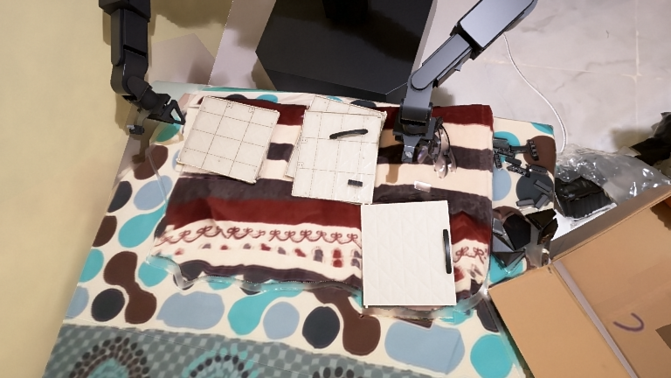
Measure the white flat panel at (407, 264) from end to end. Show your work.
Actual size ≈ 27.7 cm
Endpoints: (406, 203), (409, 305)
Size in the image = √((409 − 406)² + (305 − 203)²) = 102 px
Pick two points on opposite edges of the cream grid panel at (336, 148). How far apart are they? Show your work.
Actual size ≈ 28.2 cm
Endpoints: (331, 200), (341, 112)
Size in the image = √((341 − 331)² + (200 − 112)²) = 89 px
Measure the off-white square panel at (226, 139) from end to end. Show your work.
Actual size ≈ 24.7 cm
Endpoints: (217, 173), (237, 102)
Size in the image = √((237 − 217)² + (173 − 102)²) = 74 px
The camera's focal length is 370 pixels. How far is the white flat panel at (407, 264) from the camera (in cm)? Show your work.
Depth = focal length × actual size / size in the image = 370 × 27.7 / 102 = 100.5 cm
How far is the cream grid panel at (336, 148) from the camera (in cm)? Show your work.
Depth = focal length × actual size / size in the image = 370 × 28.2 / 89 = 117.2 cm
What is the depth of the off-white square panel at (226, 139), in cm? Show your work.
Depth = focal length × actual size / size in the image = 370 × 24.7 / 74 = 123.5 cm
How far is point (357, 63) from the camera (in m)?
1.37
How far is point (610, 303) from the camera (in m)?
1.06
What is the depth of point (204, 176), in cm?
121.3
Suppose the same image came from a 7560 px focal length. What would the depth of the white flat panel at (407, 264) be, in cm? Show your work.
Depth = focal length × actual size / size in the image = 7560 × 27.7 / 102 = 2053.1 cm
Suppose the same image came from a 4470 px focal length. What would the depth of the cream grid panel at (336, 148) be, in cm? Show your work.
Depth = focal length × actual size / size in the image = 4470 × 28.2 / 89 = 1416.3 cm
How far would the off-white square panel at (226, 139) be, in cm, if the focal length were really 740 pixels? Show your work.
Depth = focal length × actual size / size in the image = 740 × 24.7 / 74 = 247.0 cm
